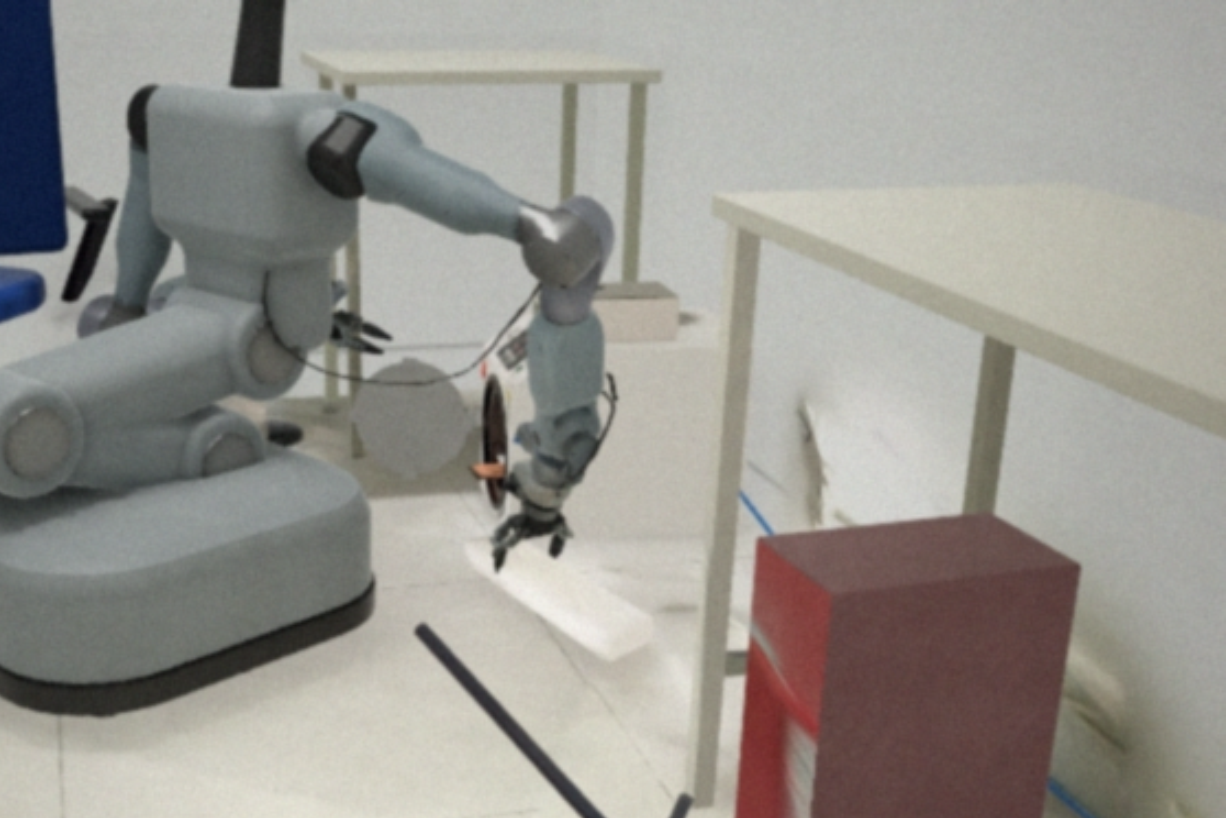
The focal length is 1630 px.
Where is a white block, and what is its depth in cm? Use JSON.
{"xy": [535, 579], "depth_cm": 254.5}
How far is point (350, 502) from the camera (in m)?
2.378
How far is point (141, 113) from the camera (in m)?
2.503
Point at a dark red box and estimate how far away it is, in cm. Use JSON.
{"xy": [868, 717], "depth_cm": 173.4}
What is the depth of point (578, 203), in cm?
215.4
